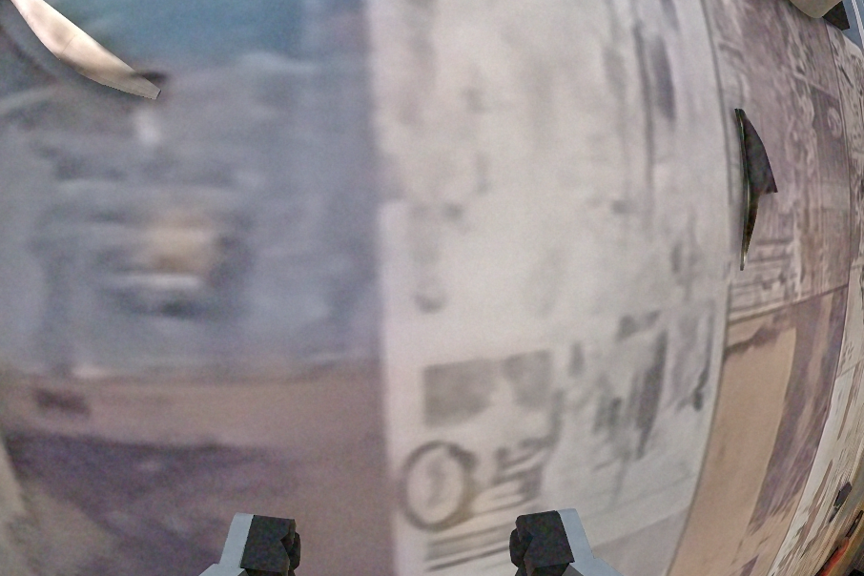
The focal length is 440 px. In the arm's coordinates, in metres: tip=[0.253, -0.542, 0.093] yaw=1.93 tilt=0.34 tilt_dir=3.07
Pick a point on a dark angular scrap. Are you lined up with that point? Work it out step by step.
Dark angular scrap: pixel (756, 170)
Where the gripper would land: (379, 432)
Offset right in the image ~ 0.192 m
Offset up in the image ~ 0.104 m
Image right, in the arm's axes = (cos(yaw), sin(yaw)) = (cos(1.93), sin(1.93)) = (-0.352, 0.936)
Image up, in the arm's axes = (-sin(yaw), cos(yaw)) = (-0.936, -0.352)
Move = offset right * image right + offset up * image up = 0.192 * (-0.352, 0.936) + 0.104 * (-0.936, -0.352) = (-0.165, 0.143) m
Target = tip + move = (0.253, -0.542) + (-0.165, 0.143) = (0.088, -0.399) m
Distance to move = sqrt((-0.165)**2 + 0.143**2) = 0.218 m
Lined up (within 0.02 m)? 0.218 >= 0.02, so no
